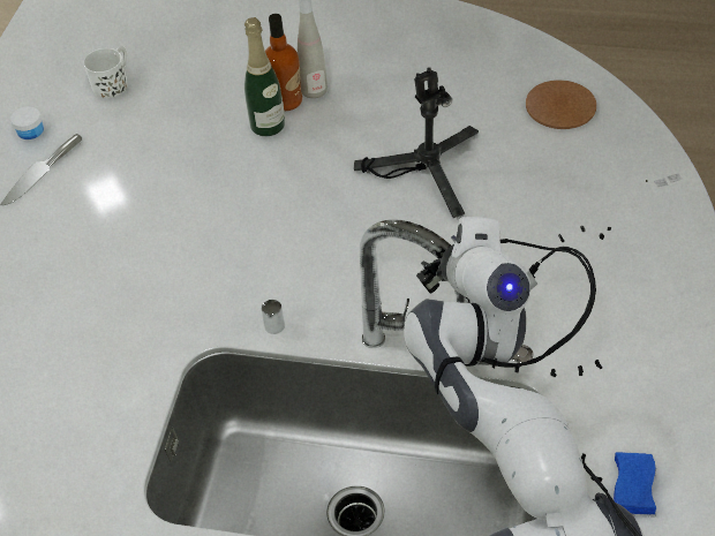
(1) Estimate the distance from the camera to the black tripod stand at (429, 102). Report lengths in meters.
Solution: About 2.37 meters.
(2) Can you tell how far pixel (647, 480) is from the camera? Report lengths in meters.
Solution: About 1.98 meters.
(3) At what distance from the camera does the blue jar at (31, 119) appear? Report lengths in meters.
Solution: About 2.67 meters.
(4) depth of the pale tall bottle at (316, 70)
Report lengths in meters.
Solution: About 2.67 meters.
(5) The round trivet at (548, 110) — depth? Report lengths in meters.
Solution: About 2.66 meters.
